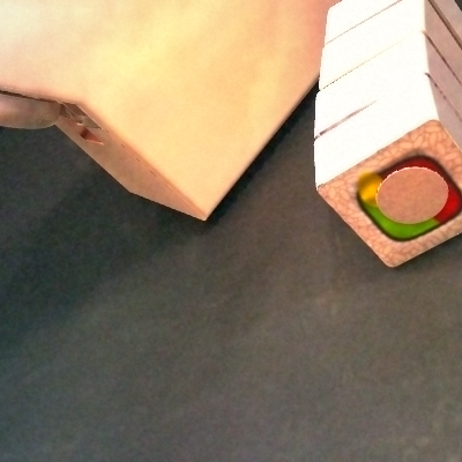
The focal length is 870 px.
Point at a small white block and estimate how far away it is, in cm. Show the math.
Location: (411, 156)
Opposite edges: (362, 111), (444, 241)
Size in pixels = sqrt((444 - 362)^2 + (241 - 111)^2) = 154 px
Actual size ≈ 4.2 cm
Depth = focal length * actual size / size in pixels = 870 * 4.2 / 154 = 23.7 cm
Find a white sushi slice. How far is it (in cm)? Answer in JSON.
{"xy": [386, 73], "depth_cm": 23.8}
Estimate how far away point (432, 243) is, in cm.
23.7
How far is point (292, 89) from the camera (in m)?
0.33
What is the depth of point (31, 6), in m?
0.27
